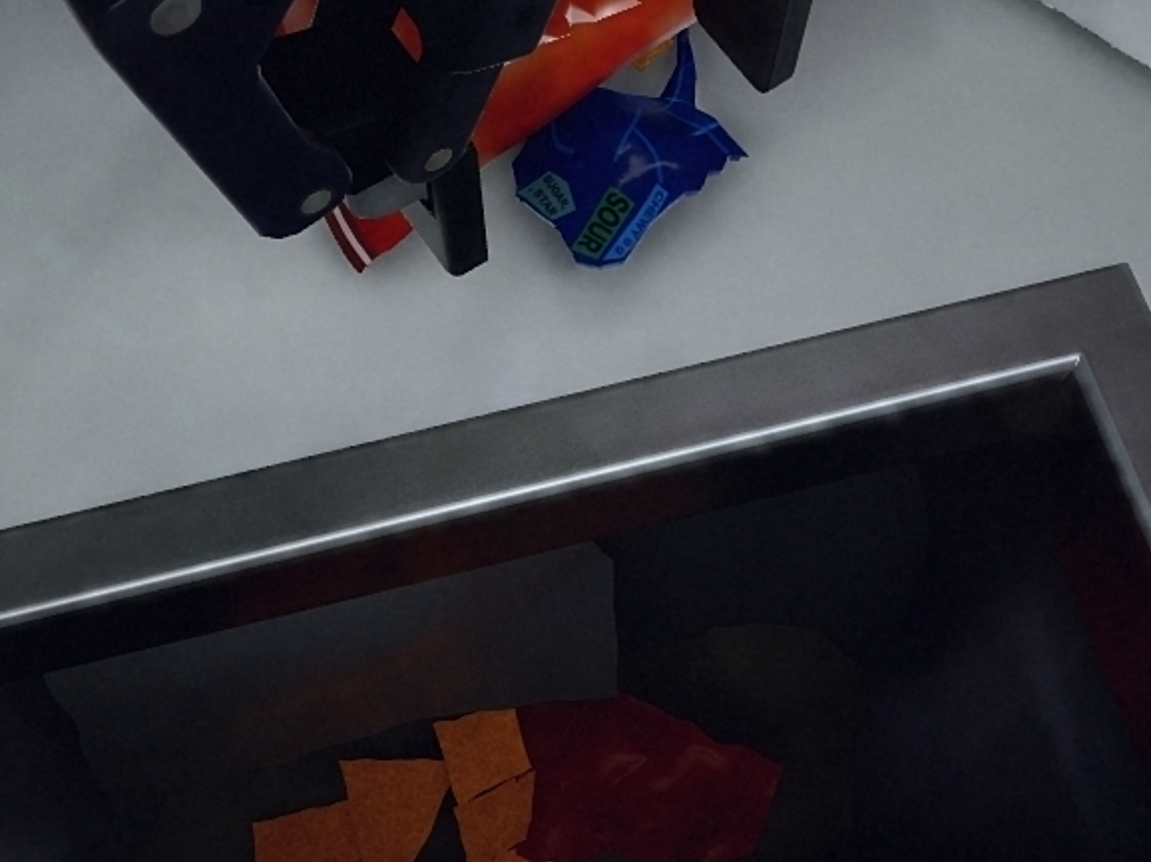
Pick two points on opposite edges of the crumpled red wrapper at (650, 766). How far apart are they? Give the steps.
True size ≈ 6.0 cm
Edge pixels: (650, 705), (650, 861)
Size in pixels = 861 - 705 = 156 px
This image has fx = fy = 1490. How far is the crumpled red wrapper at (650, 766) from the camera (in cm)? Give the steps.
Distance from the camera = focal length * true size / size in pixels = 1490 * 6.0 / 156 = 57.3 cm
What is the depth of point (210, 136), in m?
0.17
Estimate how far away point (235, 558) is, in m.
0.29
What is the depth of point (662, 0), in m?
0.29
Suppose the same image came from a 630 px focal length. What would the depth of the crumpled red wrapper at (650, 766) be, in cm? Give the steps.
Distance from the camera = focal length * true size / size in pixels = 630 * 6.0 / 156 = 24.2 cm
